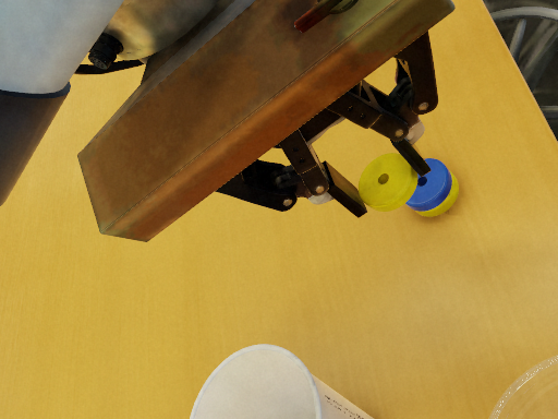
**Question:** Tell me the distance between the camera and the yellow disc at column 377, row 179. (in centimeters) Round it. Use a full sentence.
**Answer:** Seen from the camera, the yellow disc at column 377, row 179 lies at a depth of 38cm.

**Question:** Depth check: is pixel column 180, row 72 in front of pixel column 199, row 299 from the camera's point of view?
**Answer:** Yes

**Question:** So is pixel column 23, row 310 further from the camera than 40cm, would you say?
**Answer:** Yes

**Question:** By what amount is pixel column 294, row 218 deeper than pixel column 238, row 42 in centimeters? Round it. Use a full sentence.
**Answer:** The camera's distance to pixel column 294, row 218 is greater than its distance to pixel column 238, row 42 by 33cm.

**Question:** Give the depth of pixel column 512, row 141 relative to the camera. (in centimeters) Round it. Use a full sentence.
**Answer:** The distance from the camera to pixel column 512, row 141 comes out to 44cm.

